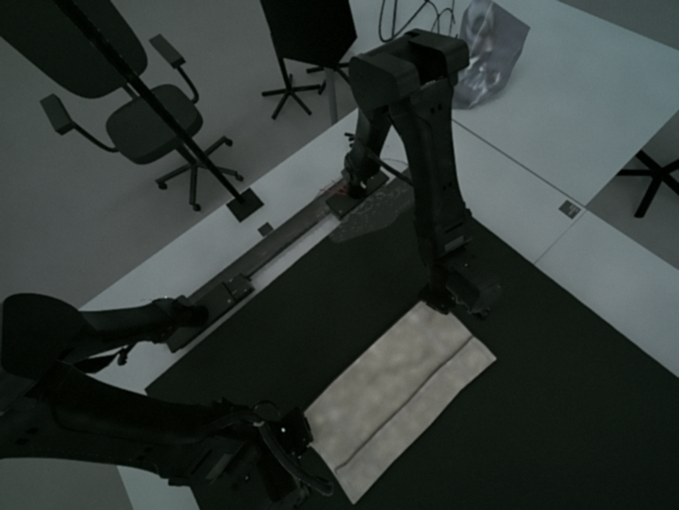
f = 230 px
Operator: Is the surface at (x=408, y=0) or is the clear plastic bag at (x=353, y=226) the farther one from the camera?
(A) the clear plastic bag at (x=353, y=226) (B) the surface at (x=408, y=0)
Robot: B
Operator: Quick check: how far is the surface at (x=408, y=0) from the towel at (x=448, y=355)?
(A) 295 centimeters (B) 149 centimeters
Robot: B
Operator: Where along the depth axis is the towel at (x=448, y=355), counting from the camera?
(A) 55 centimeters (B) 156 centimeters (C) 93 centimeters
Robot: A
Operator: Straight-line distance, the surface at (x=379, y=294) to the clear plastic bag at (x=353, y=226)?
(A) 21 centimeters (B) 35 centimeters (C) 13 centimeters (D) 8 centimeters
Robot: A
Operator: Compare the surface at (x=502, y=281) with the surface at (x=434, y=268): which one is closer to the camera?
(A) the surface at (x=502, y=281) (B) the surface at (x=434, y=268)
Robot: B
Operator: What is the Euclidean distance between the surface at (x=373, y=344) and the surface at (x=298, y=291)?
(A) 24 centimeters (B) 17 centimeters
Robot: A
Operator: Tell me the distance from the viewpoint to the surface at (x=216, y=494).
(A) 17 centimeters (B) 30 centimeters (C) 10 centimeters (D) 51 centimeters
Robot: D
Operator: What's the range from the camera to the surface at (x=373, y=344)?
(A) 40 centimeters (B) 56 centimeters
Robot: B
